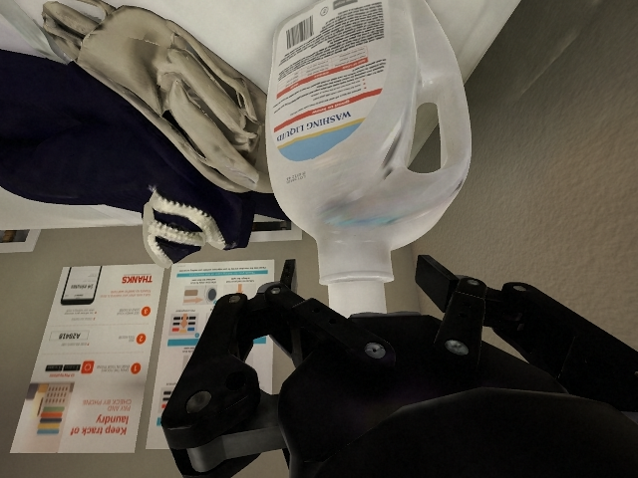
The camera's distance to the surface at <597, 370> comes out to 6 cm.
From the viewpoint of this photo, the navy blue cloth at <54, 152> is 27 cm away.
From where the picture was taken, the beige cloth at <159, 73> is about 24 cm away.
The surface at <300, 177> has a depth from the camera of 18 cm.
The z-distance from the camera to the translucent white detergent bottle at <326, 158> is 17 cm.
